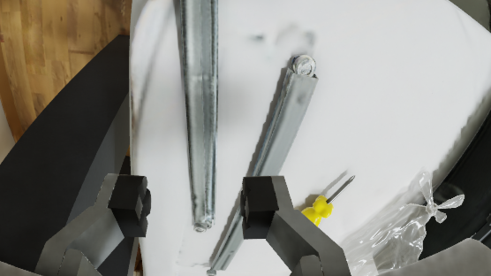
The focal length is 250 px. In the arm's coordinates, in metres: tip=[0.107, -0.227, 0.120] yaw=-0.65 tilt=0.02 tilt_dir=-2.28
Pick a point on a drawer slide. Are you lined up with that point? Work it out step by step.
Drawer slide: pixel (269, 153)
Going straight down, the gripper lands at: (200, 89)
Error right in the picture ≈ 0.050 m
Error up in the picture ≈ -0.049 m
Picture right, in the arm's axes = (cos(yaw), sin(yaw)) = (cos(-0.65), sin(-0.65)) = (0.796, -0.605)
Picture up, in the arm's axes = (-sin(yaw), cos(yaw)) = (0.605, 0.796)
Move = error right × picture right + error up × picture up = 0.050 × (0.796, -0.605) + (-0.049) × (0.605, 0.796) = (0.010, -0.069) m
Target = tip + move = (0.107, -0.227) + (0.010, -0.069) = (0.117, -0.296) m
Distance to move = √(0.010² + (-0.069)²) = 0.070 m
Lined up (within 0.02 m)? 0.070 ≥ 0.02, so no
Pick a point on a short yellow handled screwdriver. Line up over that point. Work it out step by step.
Short yellow handled screwdriver: pixel (326, 209)
Going straight down, the gripper lands at: (200, 89)
Error right in the picture ≈ 0.116 m
Error up in the picture ≈ -0.114 m
Picture right, in the arm's axes = (cos(yaw), sin(yaw)) = (cos(-0.65), sin(-0.65)) = (0.796, -0.605)
Picture up, in the arm's axes = (-sin(yaw), cos(yaw)) = (0.605, 0.796)
Move = error right × picture right + error up × picture up = 0.116 × (0.796, -0.605) + (-0.114) × (0.605, 0.796) = (0.023, -0.161) m
Target = tip + move = (0.107, -0.227) + (0.023, -0.161) = (0.130, -0.388) m
Distance to move = √(0.023² + (-0.161)²) = 0.163 m
Lined up before the move (within 0.02 m)? 0.163 ≥ 0.02, so no
